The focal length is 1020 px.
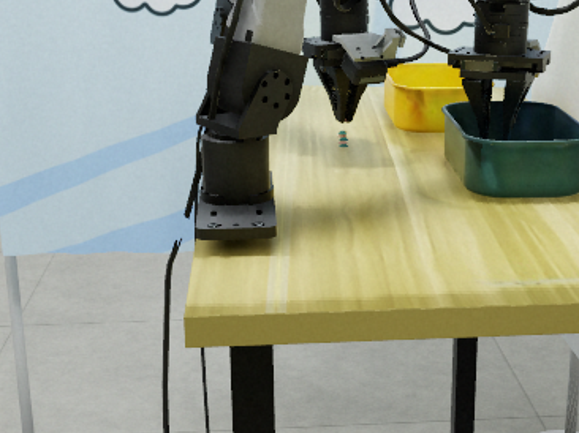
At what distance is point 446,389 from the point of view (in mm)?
2249

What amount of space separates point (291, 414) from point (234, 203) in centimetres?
129.7

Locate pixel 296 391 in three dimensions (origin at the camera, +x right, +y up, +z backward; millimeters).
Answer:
(16, -386, -2259)

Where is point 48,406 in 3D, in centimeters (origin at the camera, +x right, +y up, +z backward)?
(-51.6, -40.9, -221.6)

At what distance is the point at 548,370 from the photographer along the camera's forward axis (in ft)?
7.638

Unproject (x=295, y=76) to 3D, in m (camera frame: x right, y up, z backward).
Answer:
(0.005, 0.126, -0.924)

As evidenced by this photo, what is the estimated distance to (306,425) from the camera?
210.6cm

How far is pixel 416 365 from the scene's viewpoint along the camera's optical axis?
2.369 meters

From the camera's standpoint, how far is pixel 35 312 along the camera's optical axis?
2.739 metres

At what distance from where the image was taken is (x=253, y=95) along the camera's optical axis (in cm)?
90.0

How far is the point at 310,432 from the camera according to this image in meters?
2.080

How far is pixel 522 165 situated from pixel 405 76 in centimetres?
52.6

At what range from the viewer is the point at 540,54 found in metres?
1.079

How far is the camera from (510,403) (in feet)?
7.143

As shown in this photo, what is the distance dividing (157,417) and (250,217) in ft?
4.427
